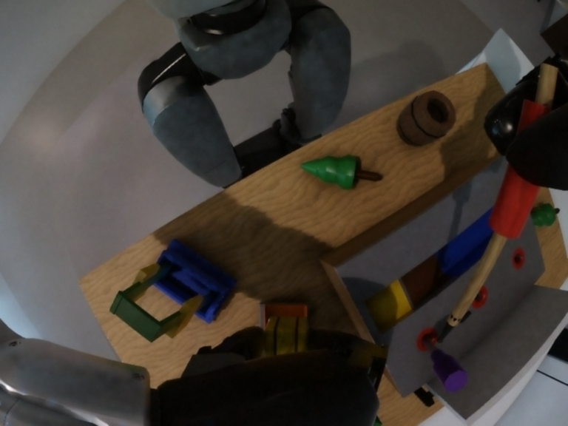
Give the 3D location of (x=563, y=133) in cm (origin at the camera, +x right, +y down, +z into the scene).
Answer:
(6.4, -1.8, 3.9)

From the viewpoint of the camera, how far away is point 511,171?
0.236 ft

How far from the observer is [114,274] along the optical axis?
22.8cm

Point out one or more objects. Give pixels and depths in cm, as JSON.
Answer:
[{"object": "barrel", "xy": [425, 117], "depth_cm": 19.7}, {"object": "fir", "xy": [332, 167], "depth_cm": 22.0}, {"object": "light grey slab", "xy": [512, 334], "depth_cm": 15.3}, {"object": "peg", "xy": [458, 376], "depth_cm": 11.0}]

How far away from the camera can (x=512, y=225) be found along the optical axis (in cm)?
7.5

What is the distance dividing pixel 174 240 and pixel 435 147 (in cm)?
26.4

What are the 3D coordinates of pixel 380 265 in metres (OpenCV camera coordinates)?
(0.063, 0.034, 0.174)

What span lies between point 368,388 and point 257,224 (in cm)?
16.9

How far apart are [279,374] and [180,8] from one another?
246 mm

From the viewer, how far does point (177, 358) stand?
0.23m

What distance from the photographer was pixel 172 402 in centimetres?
6.8

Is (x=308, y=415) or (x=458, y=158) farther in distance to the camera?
(x=458, y=158)

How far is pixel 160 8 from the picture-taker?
162 millimetres

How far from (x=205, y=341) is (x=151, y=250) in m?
0.10

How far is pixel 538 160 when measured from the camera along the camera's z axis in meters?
0.05

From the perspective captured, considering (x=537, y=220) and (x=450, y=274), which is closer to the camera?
(x=450, y=274)

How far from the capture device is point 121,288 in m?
0.23

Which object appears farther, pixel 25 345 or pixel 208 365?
pixel 208 365
